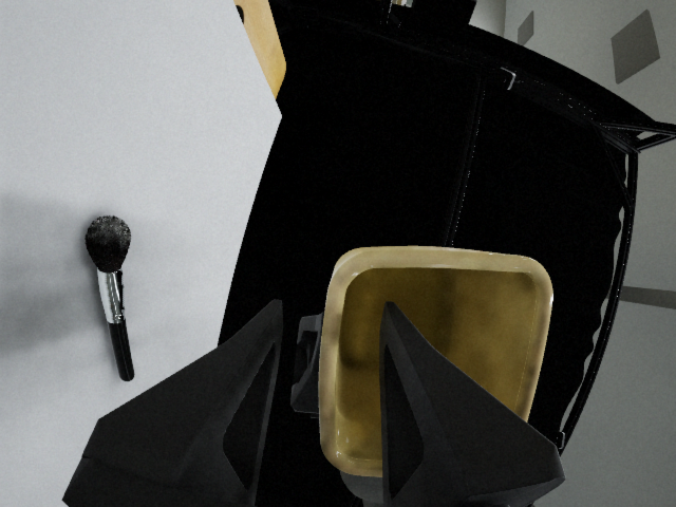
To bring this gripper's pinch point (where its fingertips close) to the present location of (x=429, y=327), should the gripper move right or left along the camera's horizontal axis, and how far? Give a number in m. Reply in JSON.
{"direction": "right", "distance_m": 0.059}

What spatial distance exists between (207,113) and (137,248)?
0.153 meters

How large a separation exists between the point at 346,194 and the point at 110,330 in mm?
1119

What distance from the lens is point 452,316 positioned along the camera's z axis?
19.6cm

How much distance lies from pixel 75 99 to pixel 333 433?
213 millimetres

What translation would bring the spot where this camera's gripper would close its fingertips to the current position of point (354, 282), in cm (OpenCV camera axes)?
(1.2, -0.4, 8.7)

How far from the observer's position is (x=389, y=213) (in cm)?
127.3

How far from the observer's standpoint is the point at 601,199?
4.066ft

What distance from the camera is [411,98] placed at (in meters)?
1.296

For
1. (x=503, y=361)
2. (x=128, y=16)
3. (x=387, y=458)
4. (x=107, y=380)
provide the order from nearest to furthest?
(x=387, y=458) < (x=503, y=361) < (x=128, y=16) < (x=107, y=380)

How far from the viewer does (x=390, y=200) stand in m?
1.266

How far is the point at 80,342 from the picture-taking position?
0.195 m

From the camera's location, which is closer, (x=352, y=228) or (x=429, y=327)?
(x=429, y=327)

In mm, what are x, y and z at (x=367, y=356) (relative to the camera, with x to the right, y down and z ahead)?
(18, 65, 203)

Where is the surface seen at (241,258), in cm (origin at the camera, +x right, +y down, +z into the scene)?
(-40.8, 2.0, 137.4)

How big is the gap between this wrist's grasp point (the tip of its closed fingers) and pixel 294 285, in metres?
1.237

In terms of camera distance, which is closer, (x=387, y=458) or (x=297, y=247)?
(x=387, y=458)

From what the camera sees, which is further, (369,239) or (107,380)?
(369,239)

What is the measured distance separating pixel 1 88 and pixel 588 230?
1758mm

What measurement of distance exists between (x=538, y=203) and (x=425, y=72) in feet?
2.494

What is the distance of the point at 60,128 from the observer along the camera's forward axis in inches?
5.25

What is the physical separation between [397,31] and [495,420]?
141.1 cm

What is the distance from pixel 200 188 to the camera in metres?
0.347

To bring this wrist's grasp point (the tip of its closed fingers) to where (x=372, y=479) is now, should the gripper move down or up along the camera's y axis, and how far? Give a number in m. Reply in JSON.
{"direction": "down", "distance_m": 0.243}

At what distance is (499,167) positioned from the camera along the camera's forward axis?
1.242 meters

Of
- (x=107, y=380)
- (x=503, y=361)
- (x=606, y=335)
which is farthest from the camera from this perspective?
(x=606, y=335)

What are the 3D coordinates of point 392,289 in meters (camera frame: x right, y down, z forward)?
(0.033, 0.022, 0.202)
